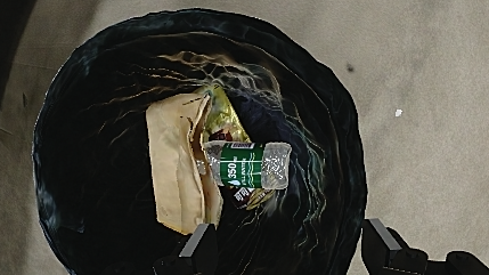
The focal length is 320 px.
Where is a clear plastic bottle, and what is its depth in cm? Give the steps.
Pixel: (246, 158)
Edge pixels: (246, 188), (248, 142)
Size in pixels = √((248 − 246)² + (188 − 142)²) = 46 px
Actual size ≈ 5.7 cm
Distance from the camera = focal length × actual size ÷ size in pixels = 320 × 5.7 ÷ 46 = 39.7 cm
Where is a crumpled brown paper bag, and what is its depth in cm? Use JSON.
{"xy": [178, 184], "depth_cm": 35.1}
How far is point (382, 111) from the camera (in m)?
0.464
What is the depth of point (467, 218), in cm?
51.5
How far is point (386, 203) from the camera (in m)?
0.502
